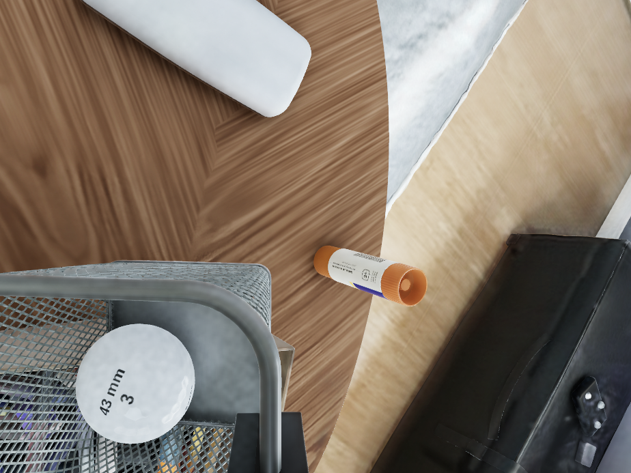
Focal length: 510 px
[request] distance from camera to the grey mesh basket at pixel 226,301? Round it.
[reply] Estimated at 0.09 metres.
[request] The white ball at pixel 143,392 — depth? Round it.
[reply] About 0.17 metres from the camera.
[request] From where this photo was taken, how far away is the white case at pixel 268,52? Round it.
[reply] Its depth is about 0.34 metres.
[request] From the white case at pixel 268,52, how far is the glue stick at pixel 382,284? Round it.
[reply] Approximately 0.17 metres.
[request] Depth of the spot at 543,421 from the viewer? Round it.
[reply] I'd estimate 1.53 metres.
